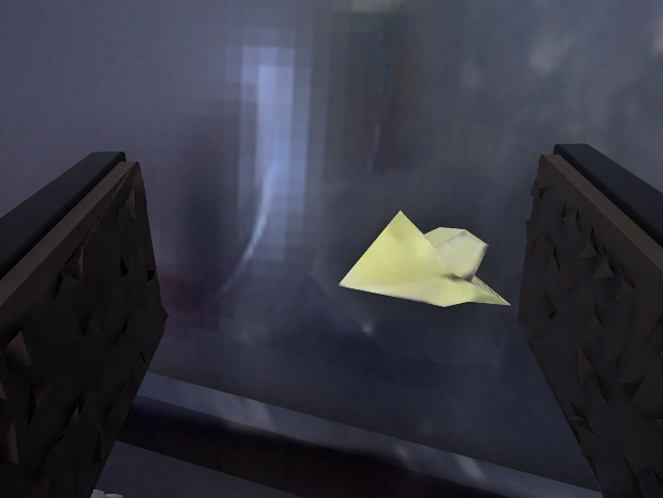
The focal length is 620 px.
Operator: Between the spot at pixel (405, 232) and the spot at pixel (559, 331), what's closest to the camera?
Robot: Closer: the spot at pixel (559, 331)
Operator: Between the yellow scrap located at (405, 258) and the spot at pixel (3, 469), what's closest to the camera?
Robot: Closer: the spot at pixel (3, 469)
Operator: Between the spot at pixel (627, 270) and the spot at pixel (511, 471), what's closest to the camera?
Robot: Closer: the spot at pixel (627, 270)
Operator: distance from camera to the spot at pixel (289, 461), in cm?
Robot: It's about 11.5 cm away.
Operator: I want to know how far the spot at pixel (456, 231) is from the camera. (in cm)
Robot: The camera is 10.3 cm from the spot at pixel (456, 231).
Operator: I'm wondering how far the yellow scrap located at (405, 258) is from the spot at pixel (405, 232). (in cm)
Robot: Roughly 0.4 cm in a straight line.
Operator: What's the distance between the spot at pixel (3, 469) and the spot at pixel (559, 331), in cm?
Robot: 5.5 cm
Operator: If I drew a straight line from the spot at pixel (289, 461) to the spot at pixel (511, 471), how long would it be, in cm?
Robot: The distance is about 4.1 cm.
